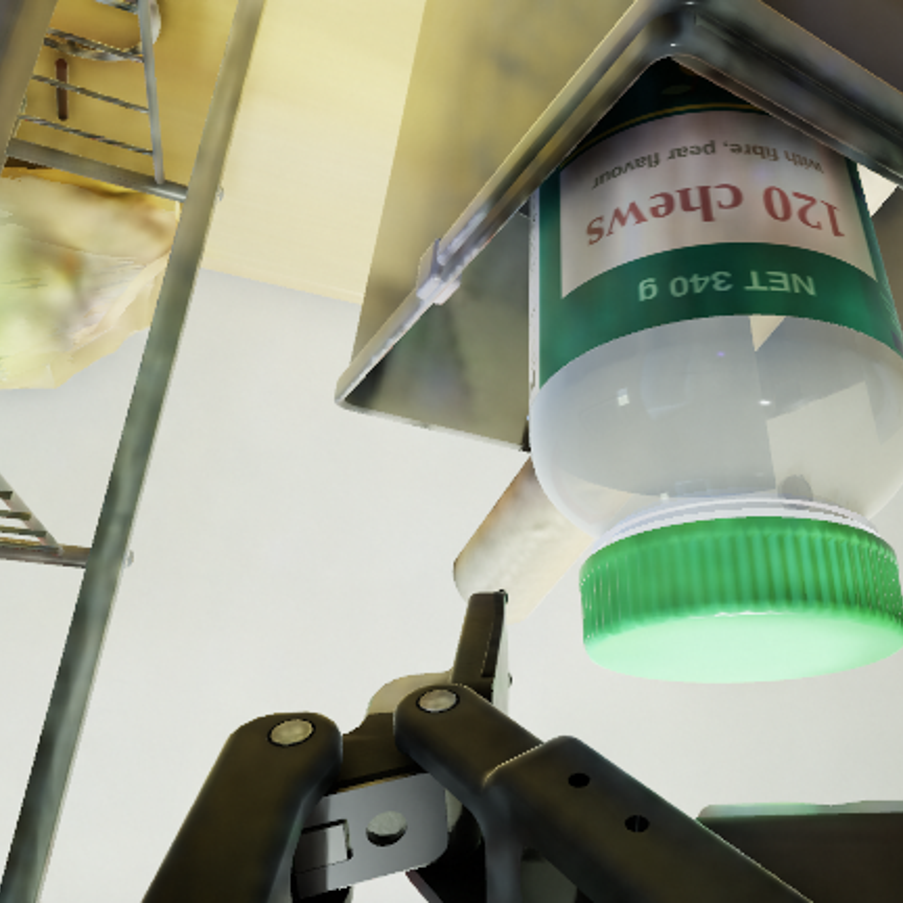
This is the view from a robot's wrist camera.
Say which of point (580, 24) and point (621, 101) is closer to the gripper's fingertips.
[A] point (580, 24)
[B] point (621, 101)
[B]
